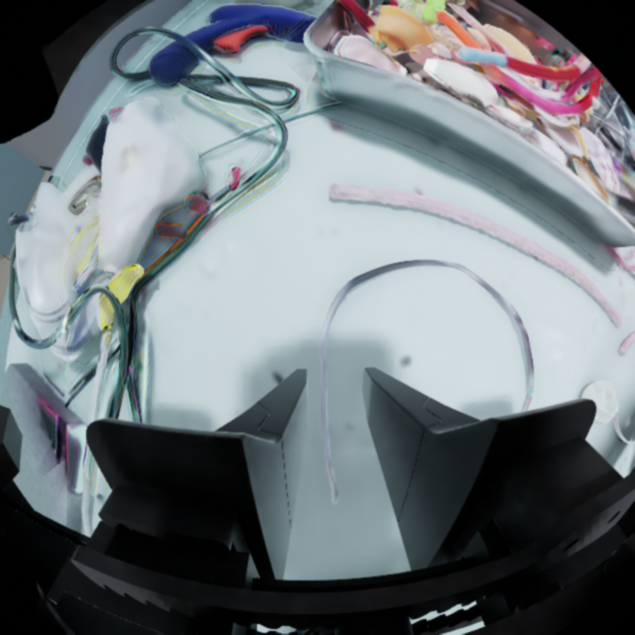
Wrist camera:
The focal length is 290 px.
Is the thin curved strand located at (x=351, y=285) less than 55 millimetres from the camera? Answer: Nope.
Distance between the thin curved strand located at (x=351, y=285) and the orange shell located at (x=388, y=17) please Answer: About 178 millimetres apart.
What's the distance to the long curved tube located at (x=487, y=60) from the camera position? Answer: Roughly 112 millimetres.
